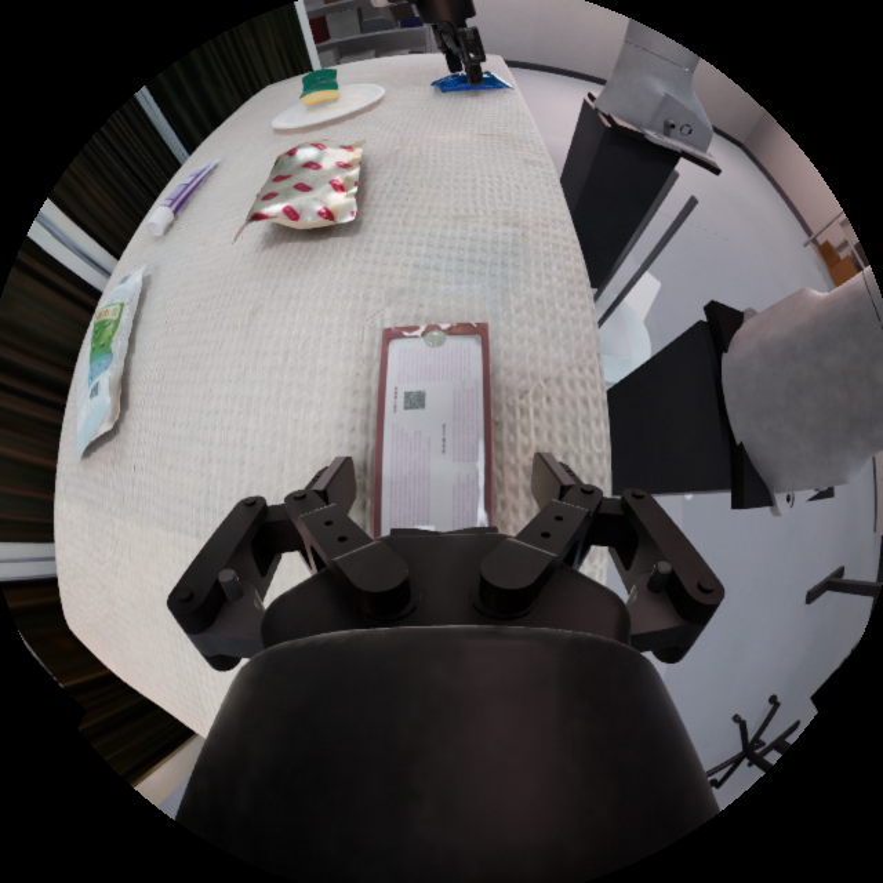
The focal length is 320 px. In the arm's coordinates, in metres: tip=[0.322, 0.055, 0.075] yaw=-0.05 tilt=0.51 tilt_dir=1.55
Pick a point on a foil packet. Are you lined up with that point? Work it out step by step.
Foil packet: pixel (312, 175)
Spot straight below the gripper: (444, 471)
Offset right in the image ≈ -0.101 m
Offset up in the image ≈ 0.233 m
Image right, in the arm's axes = (cos(yaw), sin(yaw)) = (cos(-0.05), sin(-0.05)) = (0.999, -0.050)
Image up, in the arm's axes = (-sin(yaw), cos(yaw)) = (0.050, 0.999)
Move = offset right * image right + offset up * image up = -0.101 * (0.999, -0.050) + 0.233 * (0.050, 0.999) = (-0.089, 0.238) m
Goal = tip + move = (0.322, 0.055) + (-0.089, 0.238) = (0.233, 0.293) m
Length of the move = sqrt((-0.089)^2 + 0.238^2) = 0.254 m
Lined up (within 0.02 m)? 0.254 >= 0.02, so no
